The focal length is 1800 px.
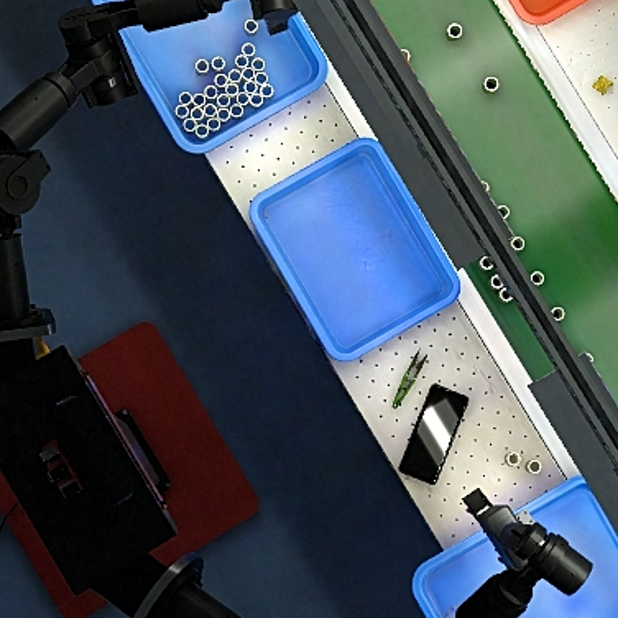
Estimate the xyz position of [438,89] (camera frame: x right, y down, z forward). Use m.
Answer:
(0.230, -0.390, 3.192)

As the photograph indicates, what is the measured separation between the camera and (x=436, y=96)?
3190 mm

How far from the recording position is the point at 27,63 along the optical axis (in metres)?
3.867

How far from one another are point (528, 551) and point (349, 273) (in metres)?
0.736

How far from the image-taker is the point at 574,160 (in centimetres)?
320.0

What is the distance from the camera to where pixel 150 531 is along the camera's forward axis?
99.72 inches

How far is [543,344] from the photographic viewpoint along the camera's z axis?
2340 mm

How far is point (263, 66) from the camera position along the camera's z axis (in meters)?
3.131

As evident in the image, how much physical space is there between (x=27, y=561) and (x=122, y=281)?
0.618 m

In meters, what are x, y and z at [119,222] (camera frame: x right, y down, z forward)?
(-0.405, -0.184, 3.848)

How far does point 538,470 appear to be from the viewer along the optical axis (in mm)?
3098

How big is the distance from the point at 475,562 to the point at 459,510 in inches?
3.71

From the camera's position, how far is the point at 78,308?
3.826 metres
